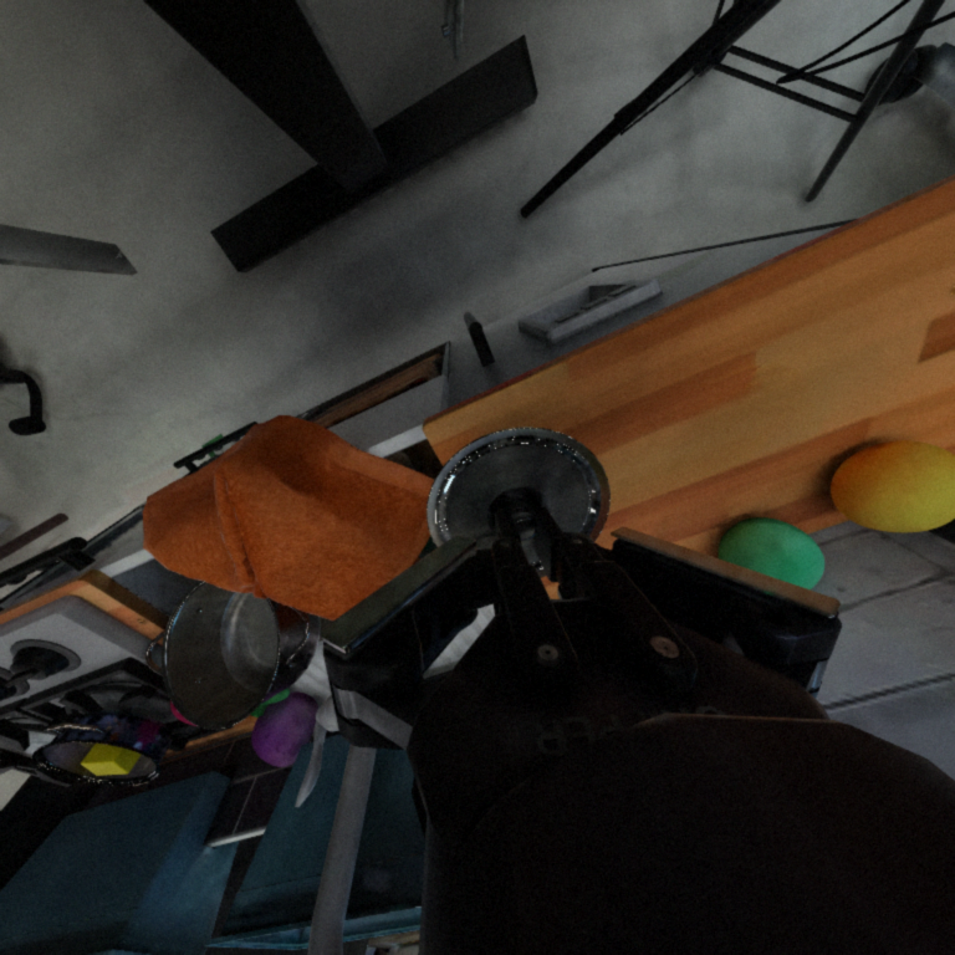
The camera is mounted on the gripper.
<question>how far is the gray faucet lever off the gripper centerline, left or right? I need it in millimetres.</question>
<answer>160mm left</answer>
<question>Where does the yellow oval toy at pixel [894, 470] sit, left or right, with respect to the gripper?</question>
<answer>right</answer>
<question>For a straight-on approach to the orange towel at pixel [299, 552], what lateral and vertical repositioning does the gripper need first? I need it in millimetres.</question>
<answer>149mm left, 46mm down</answer>
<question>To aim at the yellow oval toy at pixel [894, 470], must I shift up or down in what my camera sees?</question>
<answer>up</answer>
